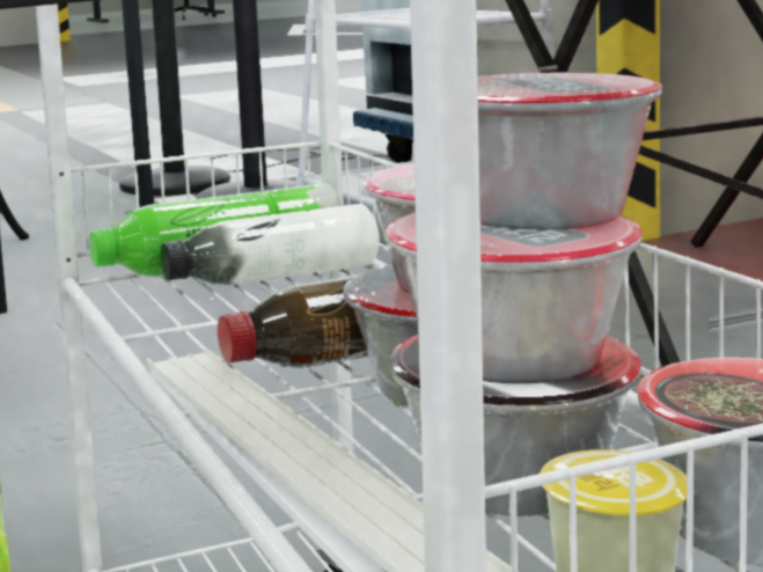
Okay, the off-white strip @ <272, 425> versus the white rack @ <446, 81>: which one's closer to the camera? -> The white rack is in front.
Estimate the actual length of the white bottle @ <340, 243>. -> around 0.162 metres
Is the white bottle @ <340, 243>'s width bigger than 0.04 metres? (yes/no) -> Yes.
